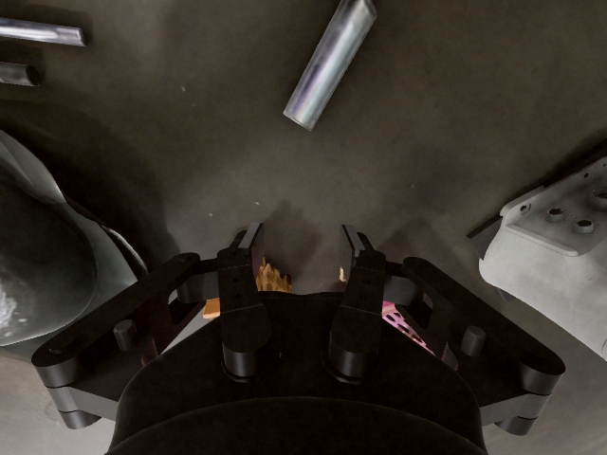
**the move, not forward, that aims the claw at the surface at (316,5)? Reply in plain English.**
To aim the arm at the surface at (316,5), jog it 0.012 metres right and 0.158 metres up.

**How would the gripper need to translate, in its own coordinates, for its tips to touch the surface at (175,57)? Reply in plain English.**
The move that takes the tool tip to the surface at (175,57), in its own frame, is 0.106 metres left, 0.119 metres up and 0.107 metres forward.

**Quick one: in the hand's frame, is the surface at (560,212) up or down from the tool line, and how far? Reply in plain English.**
The TCP, moving up or down in the gripper frame to center on the surface at (560,212), needs to go 0.029 metres down.

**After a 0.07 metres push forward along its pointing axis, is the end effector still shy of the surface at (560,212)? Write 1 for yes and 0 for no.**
1

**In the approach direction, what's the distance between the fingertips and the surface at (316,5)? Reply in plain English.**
Moving straight along its axis, the tool tip reaches the level of the surface at (316,5) after 0.120 metres.

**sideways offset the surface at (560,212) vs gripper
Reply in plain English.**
For the fingers to line up with the surface at (560,212), the hand should shift 0.301 metres right.

